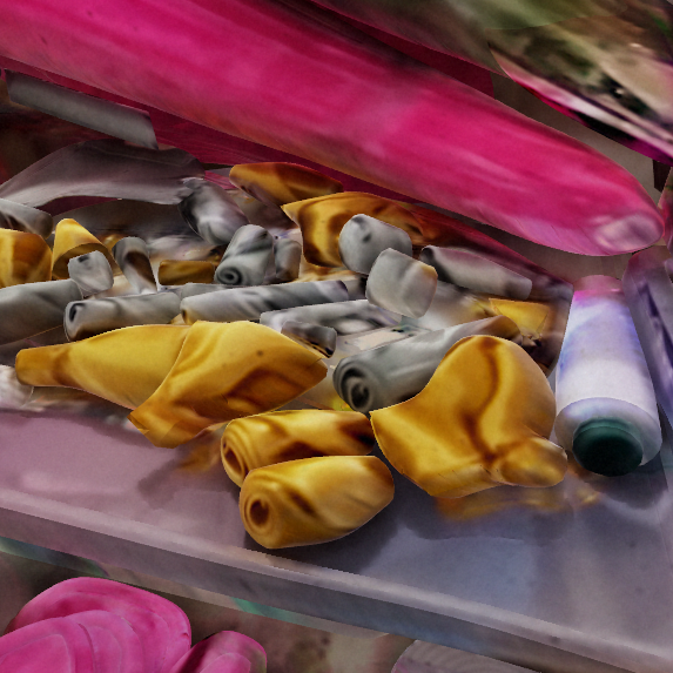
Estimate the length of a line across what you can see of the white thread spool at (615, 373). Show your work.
True size ~ 2.2 cm
Edge pixels: (555, 384), (648, 368)
Apparent size = sqrt((648 - 555)**2 + (384 - 368)**2) = 94 px
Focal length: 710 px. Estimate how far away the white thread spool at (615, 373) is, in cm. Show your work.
Distance from the camera = focal length * true size / apparent size = 710 * 2.2 / 94 = 16.6 cm
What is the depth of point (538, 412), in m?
0.151
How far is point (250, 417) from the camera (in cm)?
14.5
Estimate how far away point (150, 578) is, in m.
0.211
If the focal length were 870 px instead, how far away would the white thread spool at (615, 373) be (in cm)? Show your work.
Distance from the camera = focal length * true size / apparent size = 870 * 2.2 / 94 = 20.4 cm
